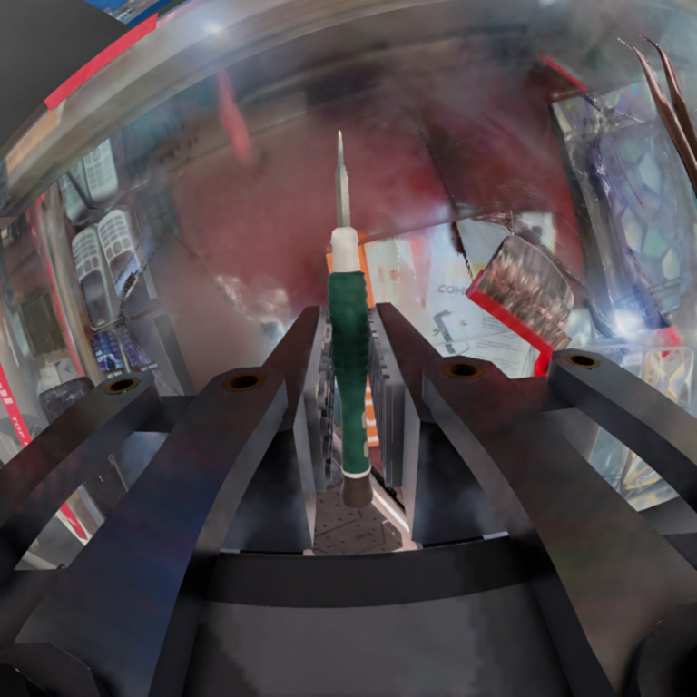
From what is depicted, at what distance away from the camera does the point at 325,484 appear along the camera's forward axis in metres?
0.062

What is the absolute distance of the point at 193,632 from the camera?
0.057ft

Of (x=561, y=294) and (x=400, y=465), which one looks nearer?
(x=400, y=465)

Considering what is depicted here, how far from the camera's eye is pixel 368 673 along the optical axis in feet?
0.052

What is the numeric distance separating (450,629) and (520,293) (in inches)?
4.47

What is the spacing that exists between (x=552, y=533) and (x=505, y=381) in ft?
0.082

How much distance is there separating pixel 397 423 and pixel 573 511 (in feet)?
0.124

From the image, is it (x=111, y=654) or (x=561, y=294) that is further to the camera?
(x=561, y=294)

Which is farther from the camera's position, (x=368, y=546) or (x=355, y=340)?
(x=368, y=546)

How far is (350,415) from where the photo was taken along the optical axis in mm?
109

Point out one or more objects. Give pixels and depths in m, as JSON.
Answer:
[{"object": "green screwdriver", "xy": [355, 467], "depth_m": 0.115}, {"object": "red brush", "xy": [544, 308], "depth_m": 0.112}, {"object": "curved metal tweezers", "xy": [678, 132], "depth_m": 0.081}]

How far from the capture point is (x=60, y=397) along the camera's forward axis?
0.182 m

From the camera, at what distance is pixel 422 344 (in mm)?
71

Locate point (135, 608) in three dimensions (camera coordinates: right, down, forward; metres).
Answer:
(-0.013, 0.016, 0.015)

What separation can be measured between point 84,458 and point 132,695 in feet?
0.099

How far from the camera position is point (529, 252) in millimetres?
113

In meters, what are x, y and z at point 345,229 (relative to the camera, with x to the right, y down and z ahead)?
(-0.001, -0.032, 0.093)

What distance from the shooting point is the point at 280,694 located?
0.014 metres
